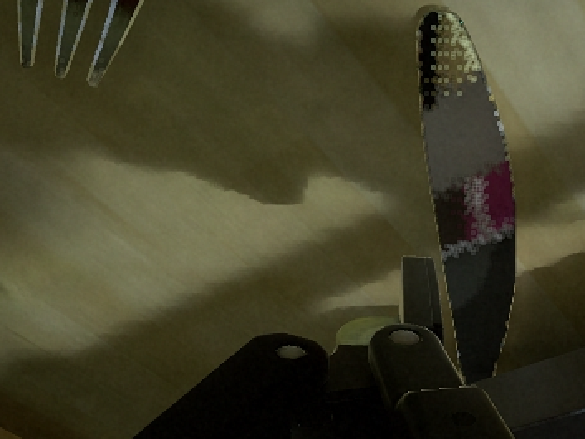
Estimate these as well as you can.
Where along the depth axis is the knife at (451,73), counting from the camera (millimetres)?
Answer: roughly 172 mm
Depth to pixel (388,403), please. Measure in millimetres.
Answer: roughly 109 mm
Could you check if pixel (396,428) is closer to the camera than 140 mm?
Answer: yep
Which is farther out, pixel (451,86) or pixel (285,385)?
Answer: pixel (451,86)
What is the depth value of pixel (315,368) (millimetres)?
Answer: roughly 115 mm
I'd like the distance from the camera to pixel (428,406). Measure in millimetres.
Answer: roughly 96 mm
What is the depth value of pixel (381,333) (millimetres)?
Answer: roughly 124 mm
